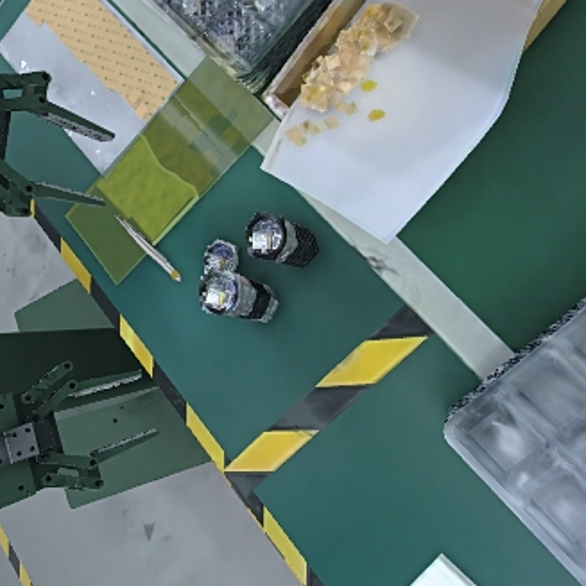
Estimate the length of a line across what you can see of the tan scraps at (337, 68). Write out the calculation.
Real size ≈ 14.2 cm
Edges: (299, 105), (404, 6)
Apparent size = √((404 − 299)² + (105 − 6)²) = 144 px
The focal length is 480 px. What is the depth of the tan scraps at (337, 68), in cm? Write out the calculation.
Distance = focal length × real size / apparent size = 480 × 14.2 / 144 = 47.3 cm
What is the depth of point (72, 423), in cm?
120.8
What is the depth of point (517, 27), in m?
0.429
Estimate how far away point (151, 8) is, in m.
0.629
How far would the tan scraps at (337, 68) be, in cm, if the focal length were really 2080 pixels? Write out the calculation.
Distance = focal length × real size / apparent size = 2080 × 14.2 / 144 = 205.1 cm
